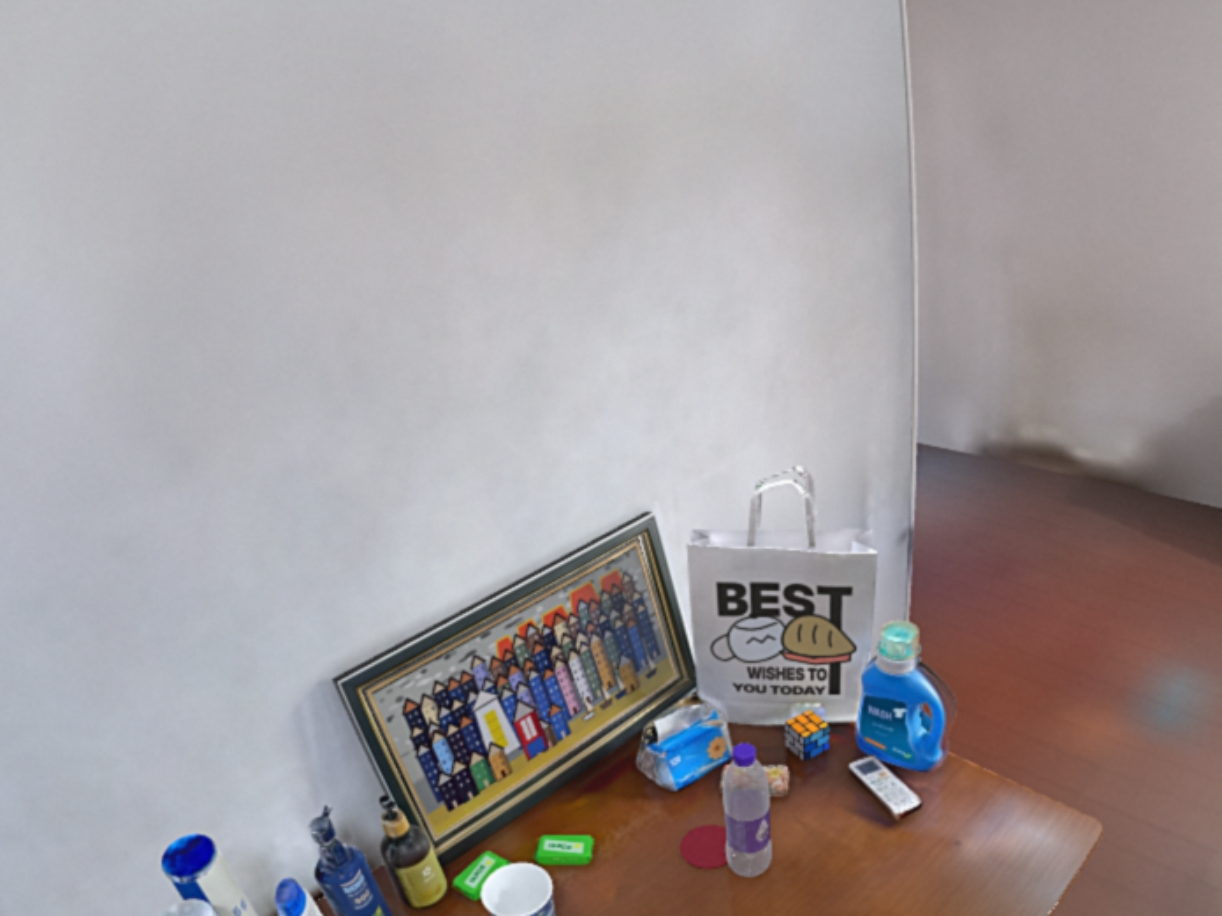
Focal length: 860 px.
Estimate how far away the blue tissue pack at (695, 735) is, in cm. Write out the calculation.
Physical size: about 15.9 cm
Edge pixels: (643, 771), (724, 716)
Apparent size = sqrt((724 - 643)^2 + (771 - 716)^2) = 98 px
Depth = focal length * physical size / apparent size = 860 * 15.9 / 98 = 139.5 cm
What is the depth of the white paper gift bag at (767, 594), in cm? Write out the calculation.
Physical size: about 29.2 cm
Edge pixels: (689, 592), (873, 598)
Apparent size = sqrt((873 - 689)^2 + (598 - 592)^2) = 184 px
Depth = focal length * physical size / apparent size = 860 * 29.2 / 184 = 136.5 cm
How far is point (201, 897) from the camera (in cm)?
71.6
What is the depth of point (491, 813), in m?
1.251
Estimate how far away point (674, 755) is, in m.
1.298
